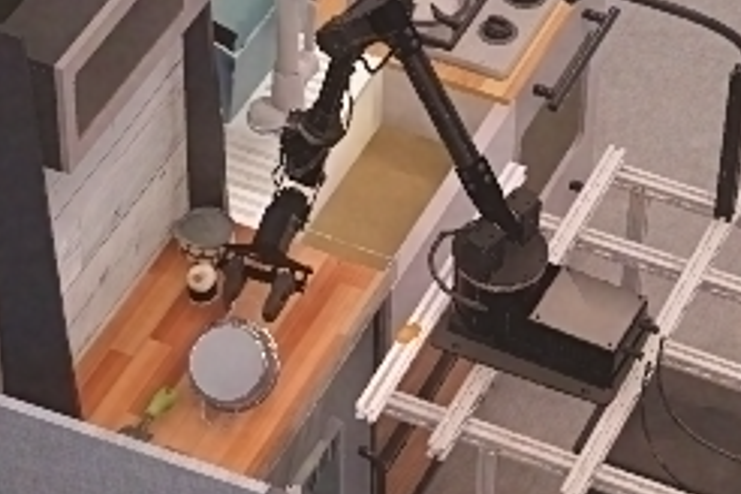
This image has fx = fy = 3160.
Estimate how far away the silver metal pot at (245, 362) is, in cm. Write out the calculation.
Physical size ≈ 10.1 cm
Opposite edges: (199, 400), (267, 331)
Size in the image = √((267 - 199)² + (400 - 331)²) = 97 px
Depth = focal length · physical size / size in the image = 3160 · 10.1 / 97 = 329.0 cm
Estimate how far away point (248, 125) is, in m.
3.58
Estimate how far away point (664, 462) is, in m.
3.36
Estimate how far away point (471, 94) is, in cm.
367.0
